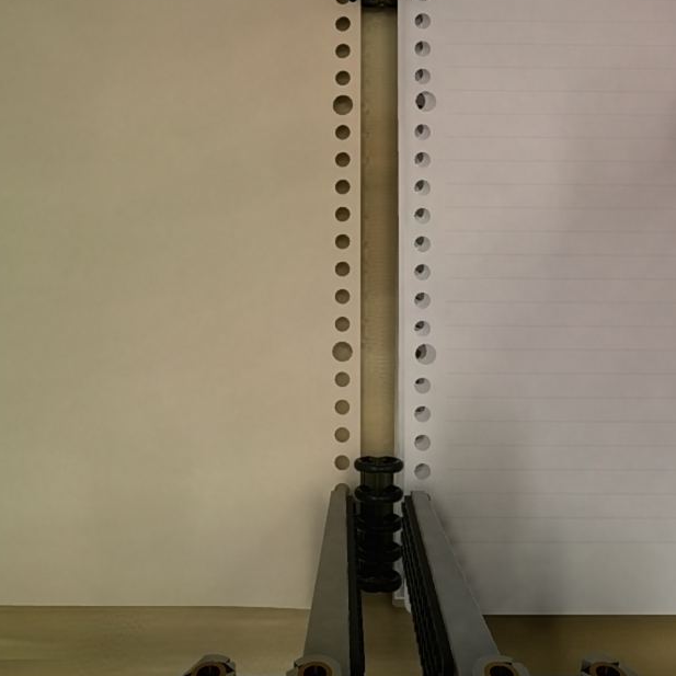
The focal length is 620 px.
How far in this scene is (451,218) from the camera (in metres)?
0.21

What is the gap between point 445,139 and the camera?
20.8 cm

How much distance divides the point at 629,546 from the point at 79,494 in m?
0.19

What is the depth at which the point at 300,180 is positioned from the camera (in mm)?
215

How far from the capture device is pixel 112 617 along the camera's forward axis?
8.53 inches

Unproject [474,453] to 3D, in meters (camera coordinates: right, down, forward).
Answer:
(0.046, 0.038, 0.205)

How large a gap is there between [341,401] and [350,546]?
0.218 ft

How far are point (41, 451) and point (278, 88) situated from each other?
0.15 meters

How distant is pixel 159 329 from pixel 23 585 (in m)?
0.10

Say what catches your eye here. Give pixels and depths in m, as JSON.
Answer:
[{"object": "white refill paper", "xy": [401, 102], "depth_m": 0.210}]

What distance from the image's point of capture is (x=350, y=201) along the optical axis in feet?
0.70

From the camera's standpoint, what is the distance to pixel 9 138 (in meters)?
0.22

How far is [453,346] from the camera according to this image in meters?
0.21

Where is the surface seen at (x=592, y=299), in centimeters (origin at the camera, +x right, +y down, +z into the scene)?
(8.5, -1.3, 20.7)

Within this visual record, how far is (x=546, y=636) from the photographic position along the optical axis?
216 mm
